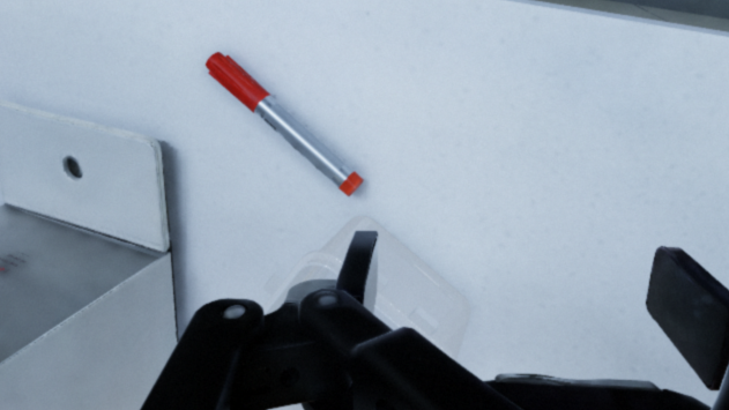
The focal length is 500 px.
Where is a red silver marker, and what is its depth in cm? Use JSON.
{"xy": [314, 144], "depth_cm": 34.7}
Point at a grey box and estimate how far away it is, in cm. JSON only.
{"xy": [30, 155], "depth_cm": 42.6}
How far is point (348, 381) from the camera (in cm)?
11.1
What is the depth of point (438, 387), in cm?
7.8
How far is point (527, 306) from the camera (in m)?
0.350
